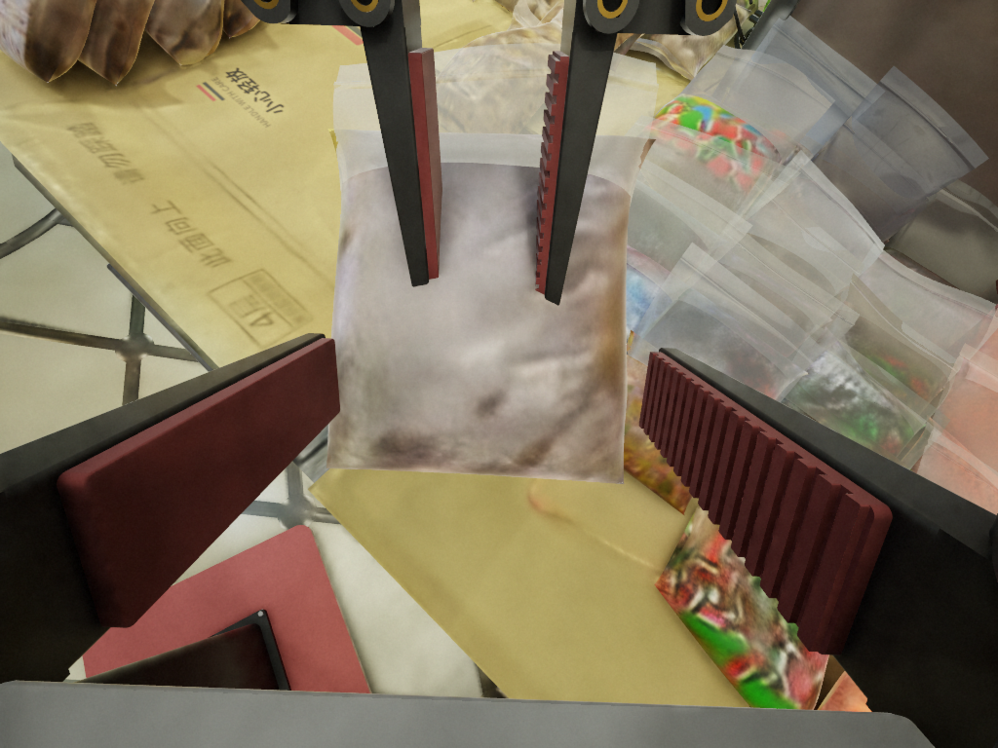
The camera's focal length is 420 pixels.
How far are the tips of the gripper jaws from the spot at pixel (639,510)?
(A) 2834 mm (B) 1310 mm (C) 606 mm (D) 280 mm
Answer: (D) 280 mm
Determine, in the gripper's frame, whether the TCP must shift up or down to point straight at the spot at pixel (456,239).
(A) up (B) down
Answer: (A) up
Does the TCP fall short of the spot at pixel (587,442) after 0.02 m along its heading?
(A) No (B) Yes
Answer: (A) No
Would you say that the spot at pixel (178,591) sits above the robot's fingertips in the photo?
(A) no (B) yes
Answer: (A) no
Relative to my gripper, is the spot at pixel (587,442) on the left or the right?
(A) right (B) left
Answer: (A) right
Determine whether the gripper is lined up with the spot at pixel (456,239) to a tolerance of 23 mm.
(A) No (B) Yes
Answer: (A) No
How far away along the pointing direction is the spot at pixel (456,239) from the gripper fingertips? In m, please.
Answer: 0.014 m
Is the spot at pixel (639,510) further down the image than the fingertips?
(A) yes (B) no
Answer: (A) yes
